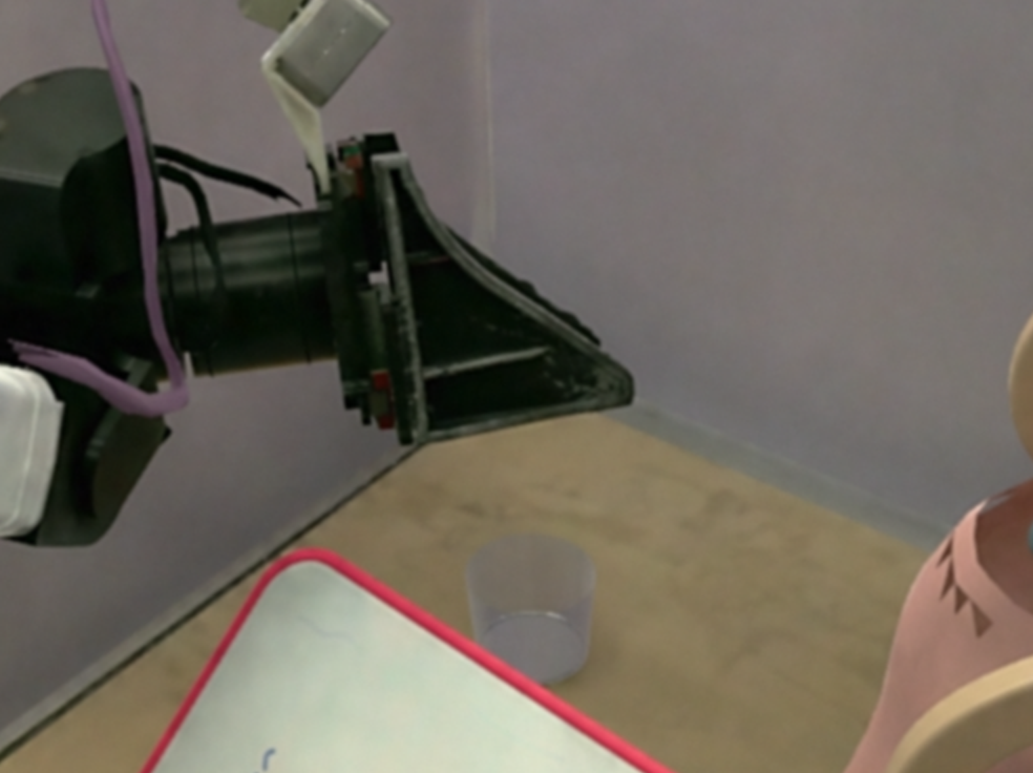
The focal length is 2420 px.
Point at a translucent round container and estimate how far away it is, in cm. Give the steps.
Position in the image: (503, 581)
Endpoints: (470, 608), (591, 608)
Span in the image = 591 - 470 = 121 px
Actual span ≈ 5.6 cm
Depth = focal length * actual span / span in the image = 2420 * 5.6 / 121 = 112.0 cm
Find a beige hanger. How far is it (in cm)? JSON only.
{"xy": [934, 760], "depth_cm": 48.5}
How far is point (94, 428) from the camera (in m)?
0.828
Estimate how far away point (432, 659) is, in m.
0.836
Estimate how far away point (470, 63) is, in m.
1.325
